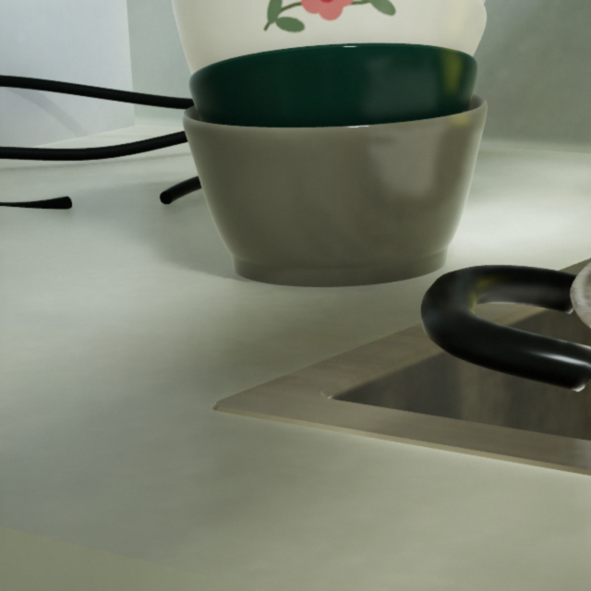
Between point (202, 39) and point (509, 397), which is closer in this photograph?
point (509, 397)

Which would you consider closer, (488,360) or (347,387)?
(488,360)

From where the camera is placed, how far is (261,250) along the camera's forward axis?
2.528 feet

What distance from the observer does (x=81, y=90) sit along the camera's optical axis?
3.882 ft

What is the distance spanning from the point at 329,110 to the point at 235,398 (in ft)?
0.550

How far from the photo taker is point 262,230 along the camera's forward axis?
764 millimetres

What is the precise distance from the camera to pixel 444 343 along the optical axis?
602 mm

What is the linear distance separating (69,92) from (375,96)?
0.476 metres

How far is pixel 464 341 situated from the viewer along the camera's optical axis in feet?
1.951

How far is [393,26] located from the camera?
0.742 m

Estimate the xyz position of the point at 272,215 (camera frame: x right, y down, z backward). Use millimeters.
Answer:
(-9, -32, -758)

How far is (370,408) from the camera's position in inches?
23.46

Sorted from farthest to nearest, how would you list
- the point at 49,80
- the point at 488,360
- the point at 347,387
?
the point at 49,80 > the point at 347,387 > the point at 488,360

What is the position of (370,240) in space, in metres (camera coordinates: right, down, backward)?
(0.030, -0.022, -0.758)

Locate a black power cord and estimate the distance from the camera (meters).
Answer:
(10, 152), 1.093 meters

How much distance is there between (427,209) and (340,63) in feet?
0.231

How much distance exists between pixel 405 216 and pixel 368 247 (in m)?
0.019

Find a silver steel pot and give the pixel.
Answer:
[540, 288]

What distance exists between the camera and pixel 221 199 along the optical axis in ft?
2.541
